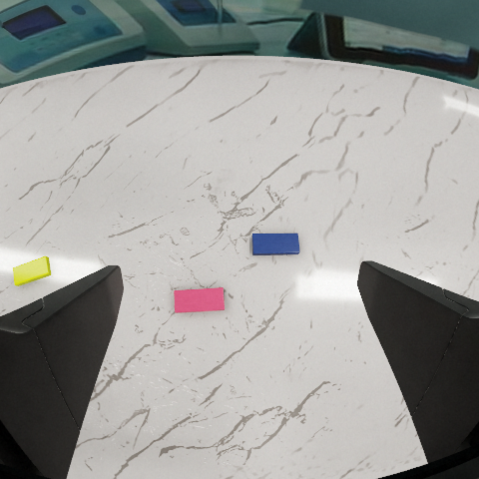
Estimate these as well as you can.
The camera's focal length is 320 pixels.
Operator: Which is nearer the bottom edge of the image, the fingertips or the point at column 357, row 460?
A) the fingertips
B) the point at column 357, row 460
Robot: B
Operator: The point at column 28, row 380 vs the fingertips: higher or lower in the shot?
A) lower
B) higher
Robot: A
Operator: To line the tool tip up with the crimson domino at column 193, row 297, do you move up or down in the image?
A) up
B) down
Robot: B
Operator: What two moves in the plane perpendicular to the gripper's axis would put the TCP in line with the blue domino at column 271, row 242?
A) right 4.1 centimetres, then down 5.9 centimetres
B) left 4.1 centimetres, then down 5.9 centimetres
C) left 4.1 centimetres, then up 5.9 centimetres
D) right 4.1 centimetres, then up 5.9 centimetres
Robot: A
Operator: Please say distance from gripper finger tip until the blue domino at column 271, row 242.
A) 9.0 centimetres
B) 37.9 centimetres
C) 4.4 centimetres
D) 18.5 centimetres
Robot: D
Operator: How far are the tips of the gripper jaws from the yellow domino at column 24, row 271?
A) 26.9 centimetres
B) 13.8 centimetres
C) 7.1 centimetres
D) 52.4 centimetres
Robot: A
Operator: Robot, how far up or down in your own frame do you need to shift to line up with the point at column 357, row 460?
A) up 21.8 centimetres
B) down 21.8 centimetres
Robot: B
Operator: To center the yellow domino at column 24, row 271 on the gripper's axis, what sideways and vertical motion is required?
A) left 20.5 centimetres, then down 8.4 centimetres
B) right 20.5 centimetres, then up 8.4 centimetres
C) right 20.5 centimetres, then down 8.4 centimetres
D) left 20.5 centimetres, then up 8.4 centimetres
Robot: A
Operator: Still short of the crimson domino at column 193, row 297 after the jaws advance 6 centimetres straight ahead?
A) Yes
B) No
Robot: A
